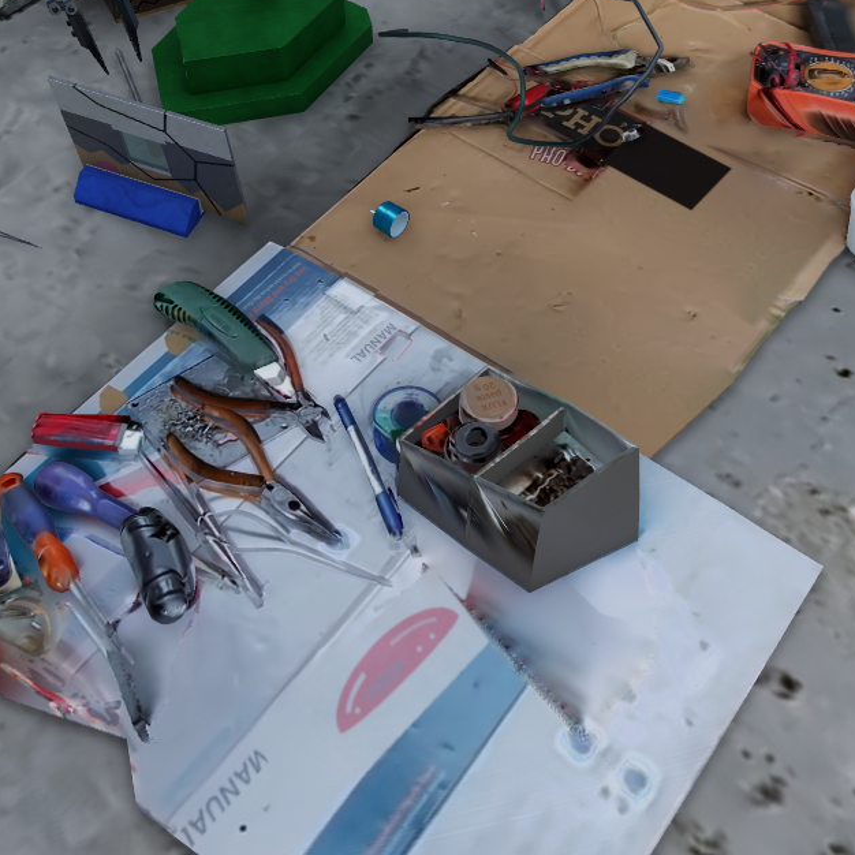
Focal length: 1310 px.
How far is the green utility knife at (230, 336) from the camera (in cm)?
109.2
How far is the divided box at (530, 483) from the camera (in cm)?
92.7
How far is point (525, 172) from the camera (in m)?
1.184
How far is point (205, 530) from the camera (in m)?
0.928
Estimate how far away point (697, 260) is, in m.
1.124
